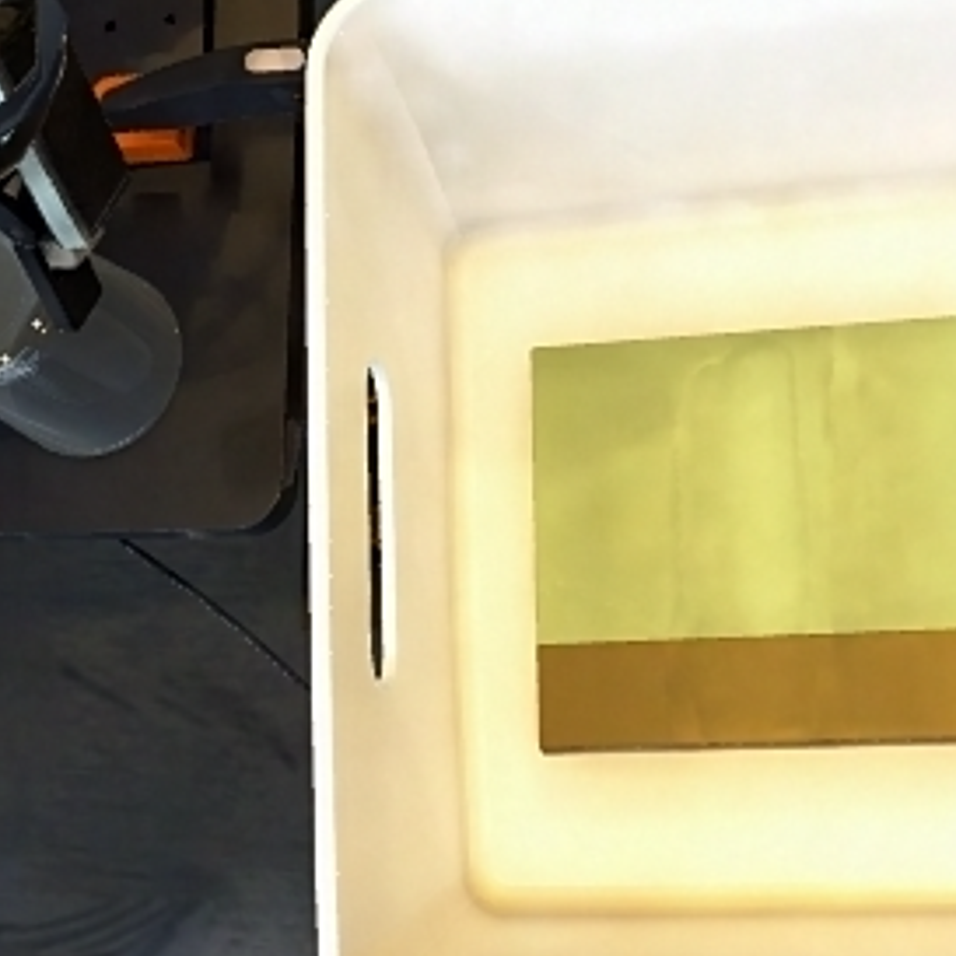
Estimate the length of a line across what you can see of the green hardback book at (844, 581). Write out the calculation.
Physical span ≈ 14.7 cm
Opposite edges: (838, 325), (849, 749)
Apparent span = √((849 − 838)² + (749 − 325)²) = 424 px
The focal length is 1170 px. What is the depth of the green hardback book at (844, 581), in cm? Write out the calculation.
Depth = focal length × physical span / apparent span = 1170 × 14.7 / 424 = 40.6 cm
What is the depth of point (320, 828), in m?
0.30
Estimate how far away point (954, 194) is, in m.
0.44
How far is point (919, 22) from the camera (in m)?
0.34
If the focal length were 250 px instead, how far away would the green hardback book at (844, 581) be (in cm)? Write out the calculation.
Depth = focal length × physical span / apparent span = 250 × 14.7 / 424 = 8.7 cm
